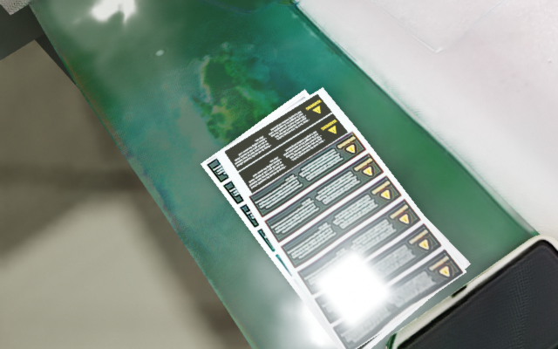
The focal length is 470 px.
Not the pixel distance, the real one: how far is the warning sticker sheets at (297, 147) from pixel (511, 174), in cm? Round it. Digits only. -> 20
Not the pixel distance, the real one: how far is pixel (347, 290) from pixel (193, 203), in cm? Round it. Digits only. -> 16
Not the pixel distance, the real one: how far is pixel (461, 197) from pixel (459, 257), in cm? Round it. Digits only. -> 6
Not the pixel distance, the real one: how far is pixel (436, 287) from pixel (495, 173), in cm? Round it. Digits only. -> 12
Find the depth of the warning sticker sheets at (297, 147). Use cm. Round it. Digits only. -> 45
